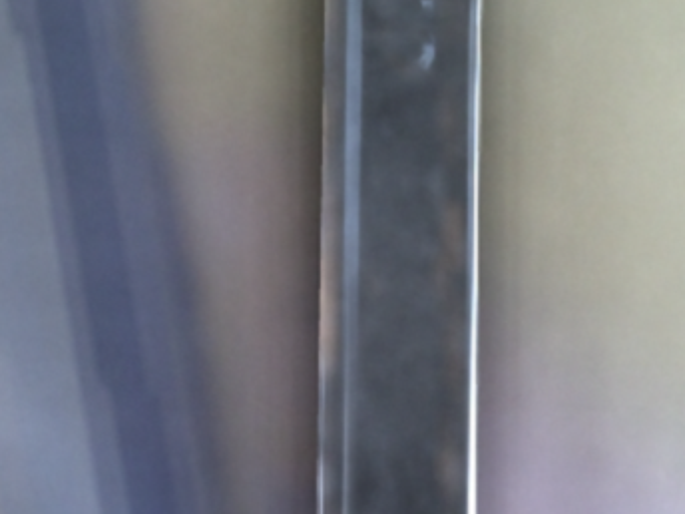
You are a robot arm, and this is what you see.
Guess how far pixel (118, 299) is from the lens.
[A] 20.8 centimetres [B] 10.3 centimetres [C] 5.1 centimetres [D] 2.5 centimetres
B
